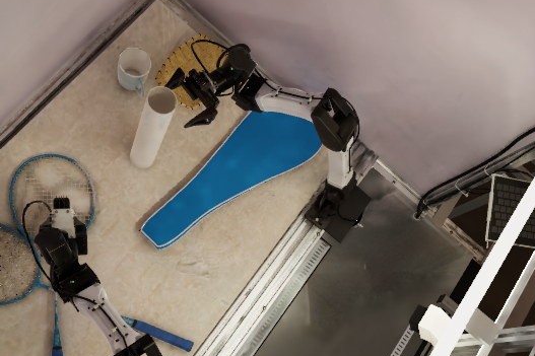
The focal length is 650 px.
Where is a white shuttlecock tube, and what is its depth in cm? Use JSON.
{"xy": [151, 135], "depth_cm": 153.7}
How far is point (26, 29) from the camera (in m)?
1.413
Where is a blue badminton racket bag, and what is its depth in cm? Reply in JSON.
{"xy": [241, 166], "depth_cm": 185.0}
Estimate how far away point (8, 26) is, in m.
1.330
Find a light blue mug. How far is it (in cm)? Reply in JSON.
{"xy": [136, 62], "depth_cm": 176.9}
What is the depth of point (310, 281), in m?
1.891
